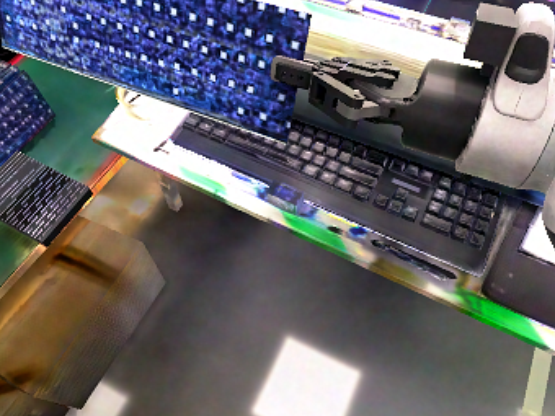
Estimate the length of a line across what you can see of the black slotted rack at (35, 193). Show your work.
Real size ≈ 14.0 cm
Opposite edges: (12, 228), (47, 166)
Apparent size = √((47 − 12)² + (228 − 166)²) = 71 px
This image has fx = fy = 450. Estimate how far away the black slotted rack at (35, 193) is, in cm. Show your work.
Distance from the camera = focal length × real size ÷ apparent size = 450 × 14.0 ÷ 71 = 88.7 cm
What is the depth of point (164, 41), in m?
0.450
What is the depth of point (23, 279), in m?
1.037
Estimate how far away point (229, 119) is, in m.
0.460
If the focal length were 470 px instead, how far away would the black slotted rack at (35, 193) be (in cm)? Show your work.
Distance from the camera = focal length × real size ÷ apparent size = 470 × 14.0 ÷ 71 = 92.7 cm
